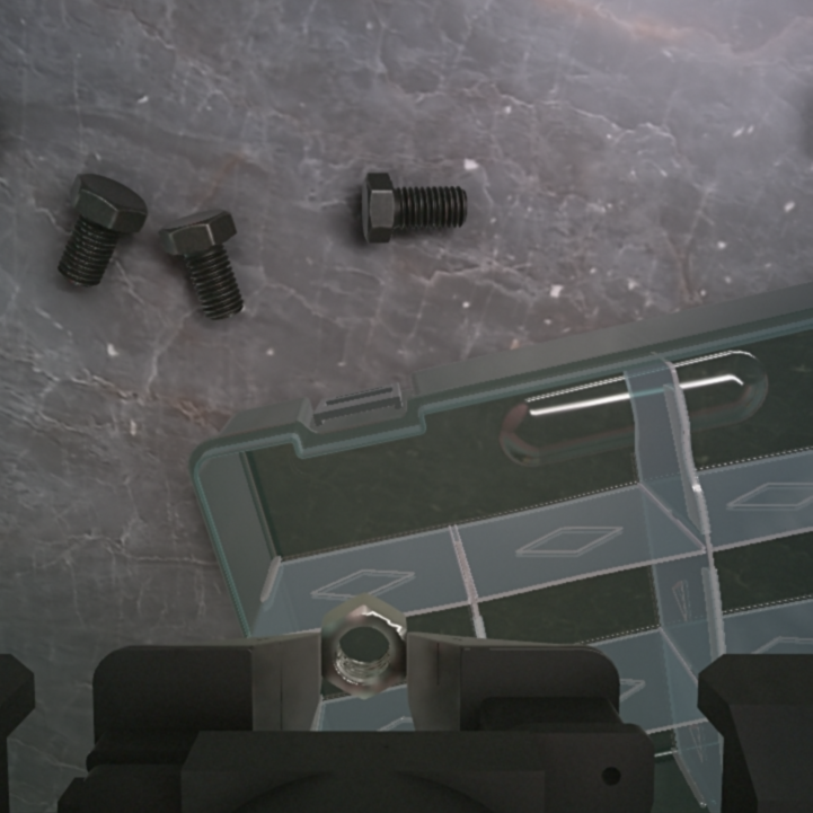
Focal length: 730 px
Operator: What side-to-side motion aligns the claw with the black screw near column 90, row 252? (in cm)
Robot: left: 9 cm
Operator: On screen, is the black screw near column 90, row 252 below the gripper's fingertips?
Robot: no
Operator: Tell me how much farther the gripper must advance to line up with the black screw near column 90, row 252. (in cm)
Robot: roughly 4 cm
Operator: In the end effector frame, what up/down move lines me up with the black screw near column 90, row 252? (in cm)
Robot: up: 11 cm
